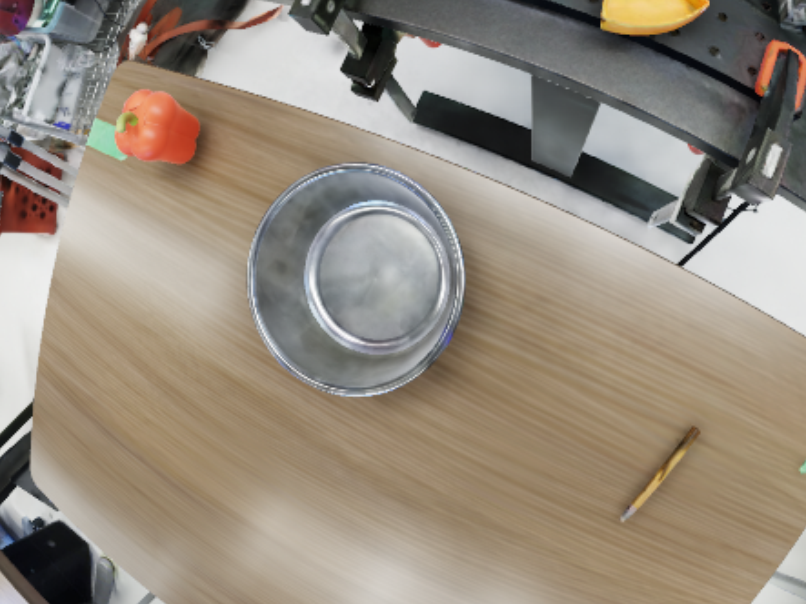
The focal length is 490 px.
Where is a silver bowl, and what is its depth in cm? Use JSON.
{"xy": [339, 244], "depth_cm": 29.4}
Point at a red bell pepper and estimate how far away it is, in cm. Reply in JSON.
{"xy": [146, 137], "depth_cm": 26.2}
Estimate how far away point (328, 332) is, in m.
0.296
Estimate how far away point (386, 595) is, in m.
0.307
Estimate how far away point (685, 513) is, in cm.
25.6
